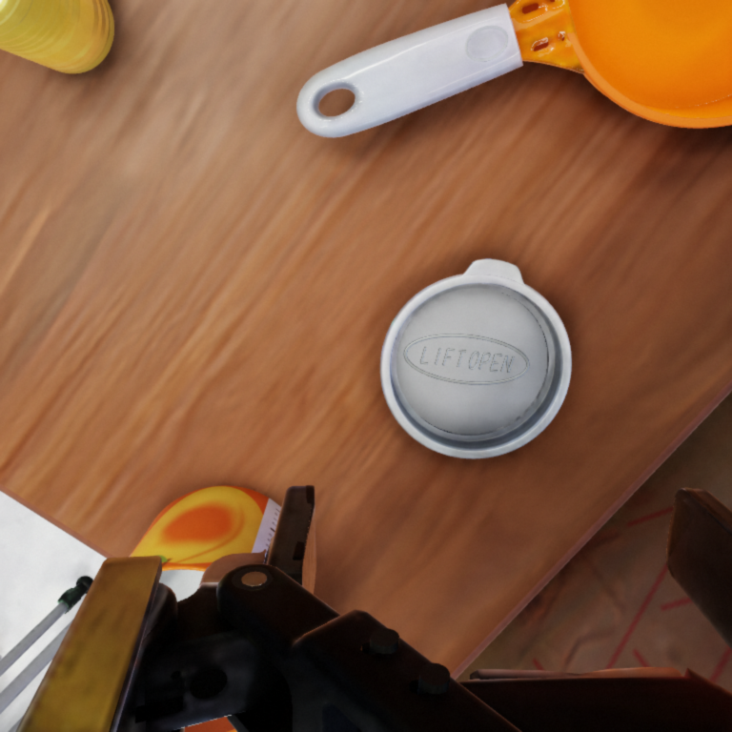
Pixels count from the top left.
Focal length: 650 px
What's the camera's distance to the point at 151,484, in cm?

24.6

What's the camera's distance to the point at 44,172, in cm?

21.7

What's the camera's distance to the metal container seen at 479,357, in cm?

23.0

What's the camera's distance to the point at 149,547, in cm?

20.8

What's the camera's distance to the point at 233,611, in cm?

10.3

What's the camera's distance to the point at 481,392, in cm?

23.3

